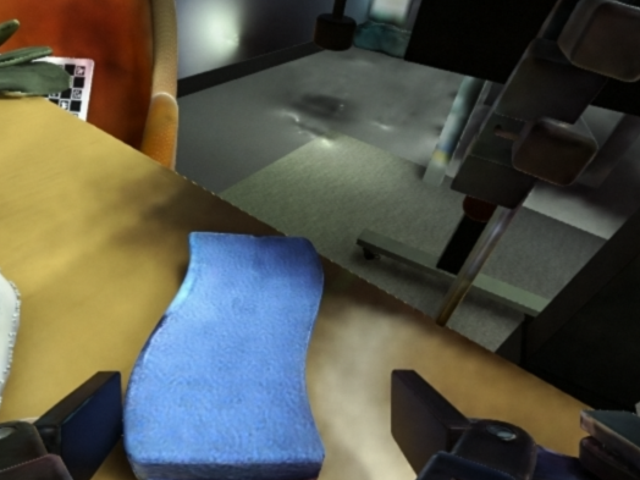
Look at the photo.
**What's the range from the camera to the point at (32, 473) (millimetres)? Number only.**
49

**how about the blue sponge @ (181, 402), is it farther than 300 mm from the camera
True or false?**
False.

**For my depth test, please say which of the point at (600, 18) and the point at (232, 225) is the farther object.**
point at (232, 225)

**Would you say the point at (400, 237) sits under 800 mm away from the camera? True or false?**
False.

